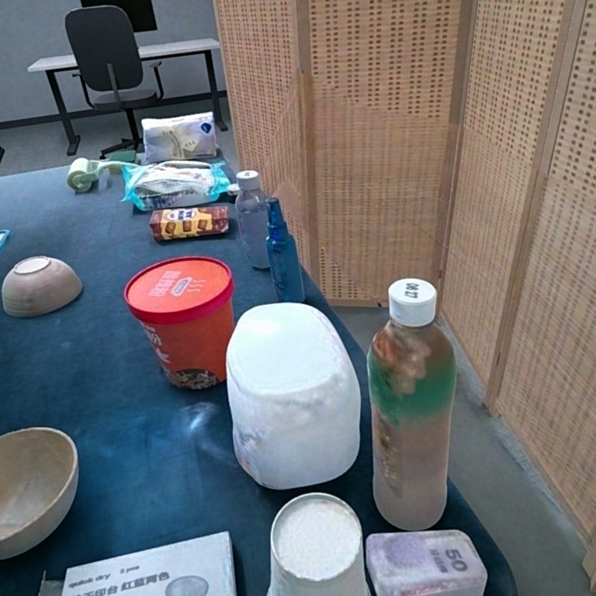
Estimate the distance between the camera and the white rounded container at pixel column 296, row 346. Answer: roughly 0.42 m
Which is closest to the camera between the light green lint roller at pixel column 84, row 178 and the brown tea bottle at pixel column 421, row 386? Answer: the brown tea bottle
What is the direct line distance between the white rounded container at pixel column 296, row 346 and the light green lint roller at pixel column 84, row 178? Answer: roughly 0.95 m
